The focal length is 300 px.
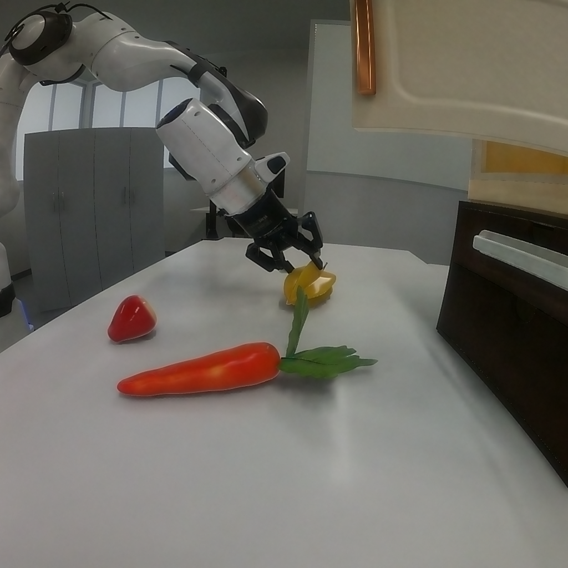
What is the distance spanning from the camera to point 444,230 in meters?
1.496

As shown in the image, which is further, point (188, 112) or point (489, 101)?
point (188, 112)

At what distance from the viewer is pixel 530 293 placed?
0.229 m

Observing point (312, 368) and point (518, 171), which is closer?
point (312, 368)

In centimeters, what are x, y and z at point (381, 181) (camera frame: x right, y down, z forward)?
(52.7, -55.7, 147.3)

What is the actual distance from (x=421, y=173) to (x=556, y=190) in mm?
1425

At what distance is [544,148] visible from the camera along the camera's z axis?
0.129 meters

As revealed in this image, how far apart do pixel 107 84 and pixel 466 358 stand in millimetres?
703

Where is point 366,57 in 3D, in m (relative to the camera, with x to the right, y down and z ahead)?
(0.060, -0.164, 0.165)

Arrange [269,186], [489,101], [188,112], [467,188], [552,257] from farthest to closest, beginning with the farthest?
[269,186] → [467,188] → [188,112] → [552,257] → [489,101]

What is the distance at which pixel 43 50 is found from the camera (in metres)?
0.253

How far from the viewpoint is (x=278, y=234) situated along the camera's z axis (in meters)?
0.477

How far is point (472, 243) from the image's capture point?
34.1 cm

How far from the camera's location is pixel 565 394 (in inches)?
6.42

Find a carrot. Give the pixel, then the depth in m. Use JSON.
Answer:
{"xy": [238, 365], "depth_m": 0.274}

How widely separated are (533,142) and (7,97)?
73.0 centimetres

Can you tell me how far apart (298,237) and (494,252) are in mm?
320

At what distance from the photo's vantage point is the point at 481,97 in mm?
142
